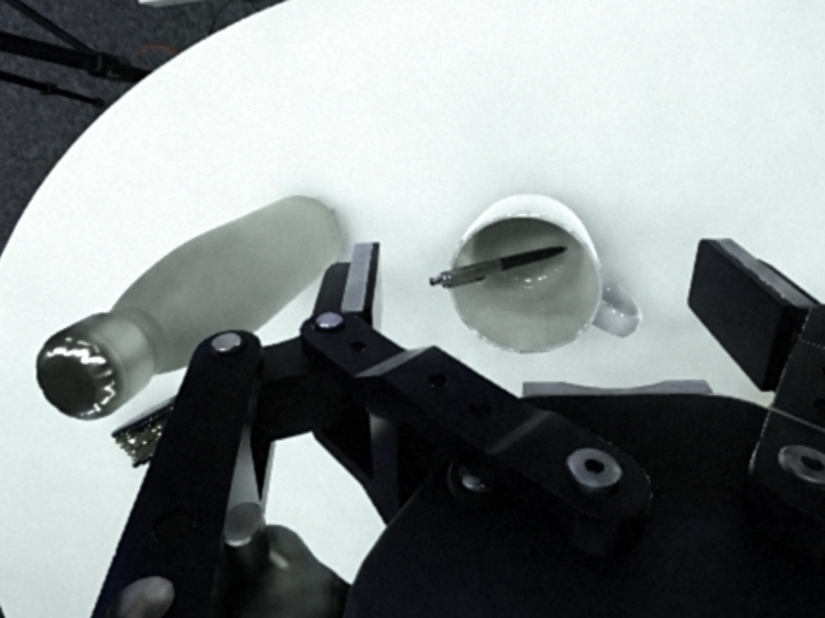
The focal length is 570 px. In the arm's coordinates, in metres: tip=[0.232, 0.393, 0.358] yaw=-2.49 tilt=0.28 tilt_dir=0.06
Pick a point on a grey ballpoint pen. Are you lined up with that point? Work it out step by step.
Grey ballpoint pen: pixel (522, 259)
Where the gripper would land: (539, 149)
Offset right in the picture ~ -0.008 m
Offset up in the picture ~ -0.067 m
Picture right, in the arm's axes = (cos(yaw), sin(yaw)) = (cos(-2.49), sin(-2.49)) = (-0.795, -0.606)
Picture up, in the arm's axes = (-sin(yaw), cos(yaw)) = (0.606, -0.795)
Move = offset right * picture right + offset up * picture up = -0.008 * (-0.795, -0.606) + (-0.067) * (0.606, -0.795) = (-0.034, 0.058) m
Goal = tip + move = (0.232, 0.393) + (-0.034, 0.058) = (0.198, 0.451) m
Length of the move = sqrt((-0.034)**2 + 0.058**2) = 0.067 m
Lined up (within 0.02 m)? 0.067 >= 0.02, so no
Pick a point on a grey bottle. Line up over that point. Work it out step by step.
Grey bottle: pixel (233, 292)
Where the gripper would land: (539, 149)
Offset right in the picture ~ -0.160 m
Offset up in the picture ~ -0.062 m
Picture right, in the arm's axes = (cos(yaw), sin(yaw)) = (cos(-2.49), sin(-2.49)) = (-0.795, -0.606)
Picture up, in the arm's axes = (-sin(yaw), cos(yaw)) = (0.606, -0.795)
Move = offset right * picture right + offset up * picture up = -0.160 * (-0.795, -0.606) + (-0.062) * (0.606, -0.795) = (0.090, 0.146) m
Goal = tip + move = (0.232, 0.393) + (0.090, 0.146) = (0.322, 0.539) m
Length of the move = sqrt(0.090**2 + 0.146**2) = 0.172 m
Lined up to begin with (within 0.02 m)? 0.172 >= 0.02, so no
